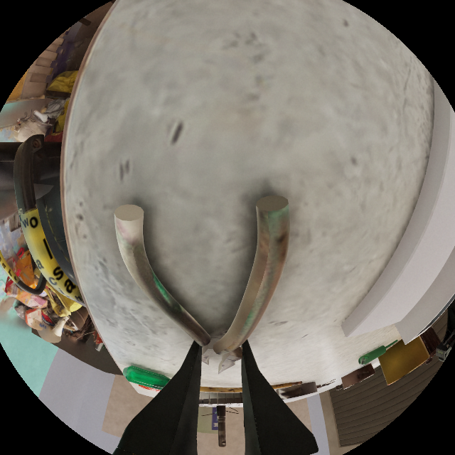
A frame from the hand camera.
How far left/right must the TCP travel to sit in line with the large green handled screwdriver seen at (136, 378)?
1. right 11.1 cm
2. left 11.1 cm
2
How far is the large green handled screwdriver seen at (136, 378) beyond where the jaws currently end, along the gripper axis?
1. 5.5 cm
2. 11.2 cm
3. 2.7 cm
3
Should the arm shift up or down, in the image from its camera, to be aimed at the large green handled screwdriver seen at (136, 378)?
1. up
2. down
2
